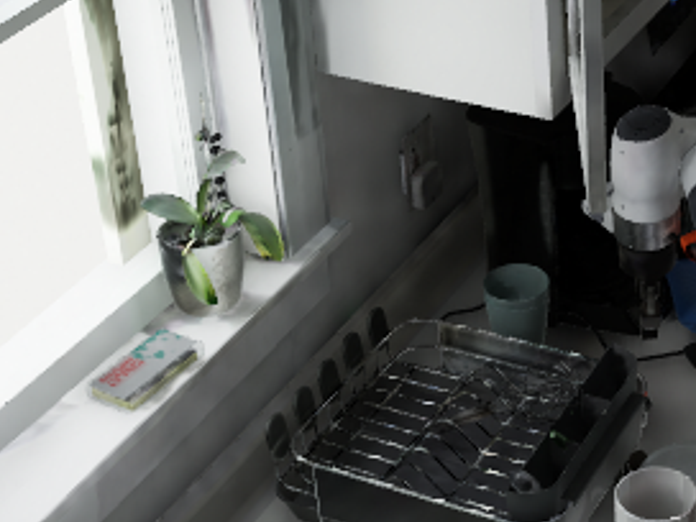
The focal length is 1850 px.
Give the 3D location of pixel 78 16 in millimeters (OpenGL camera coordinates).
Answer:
(-309, 281, -2149)

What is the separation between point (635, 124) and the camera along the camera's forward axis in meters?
2.247

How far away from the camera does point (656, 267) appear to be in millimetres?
2355

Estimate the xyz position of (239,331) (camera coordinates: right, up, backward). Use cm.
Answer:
(-12.6, -8.1, -219.1)

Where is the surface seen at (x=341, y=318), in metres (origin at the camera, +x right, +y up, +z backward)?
(-0.008, -0.077, -2.503)

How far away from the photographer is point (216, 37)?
2167 mm

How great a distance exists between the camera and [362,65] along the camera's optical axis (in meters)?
2.249

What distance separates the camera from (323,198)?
2.338 meters

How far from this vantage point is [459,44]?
2.150 m

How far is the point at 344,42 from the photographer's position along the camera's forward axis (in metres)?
2.245

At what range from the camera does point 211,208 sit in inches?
86.62

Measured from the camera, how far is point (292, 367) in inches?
95.29
